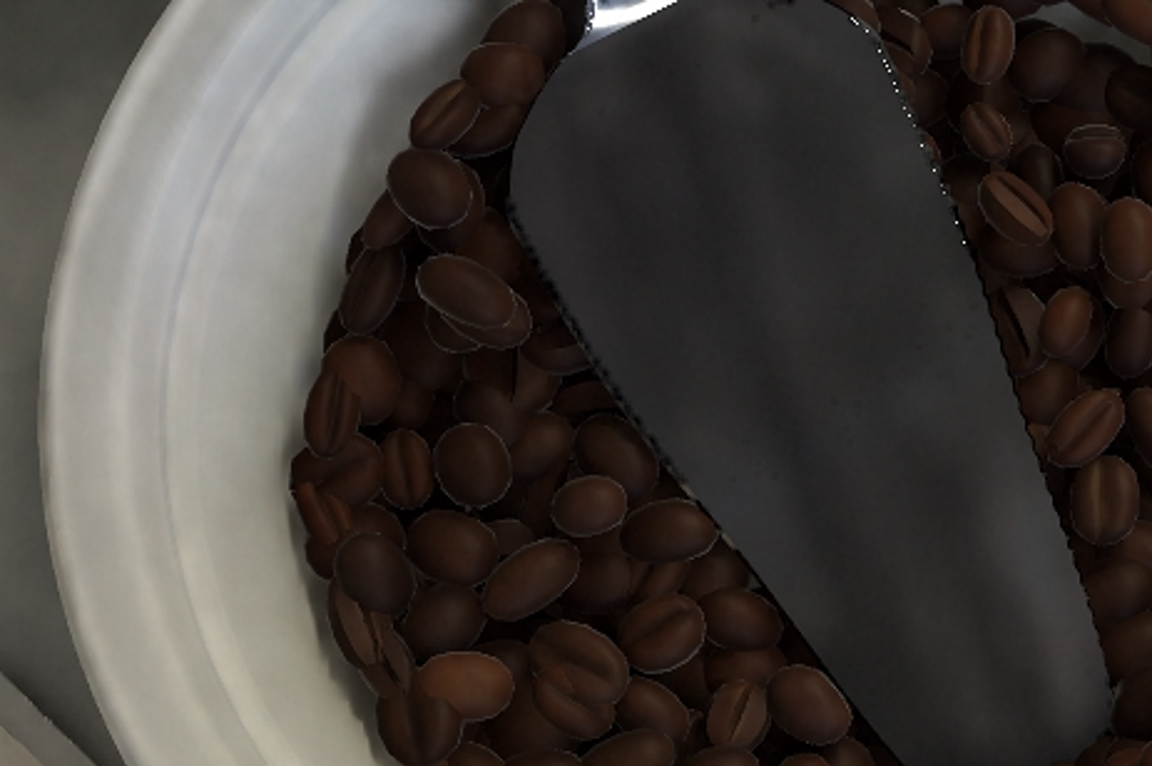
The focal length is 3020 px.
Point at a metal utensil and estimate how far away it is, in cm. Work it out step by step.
Location: (755, 235)
Edge pixels: (669, 469), (987, 296)
Size in the image = √((987 - 669)² + (469 - 296)²) = 362 px
Physical size ≈ 4.0 cm
Depth = focal length × physical size / size in the image = 3020 × 4.0 / 362 = 33.4 cm
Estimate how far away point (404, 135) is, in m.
0.339
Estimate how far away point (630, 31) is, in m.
0.328
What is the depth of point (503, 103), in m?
0.328
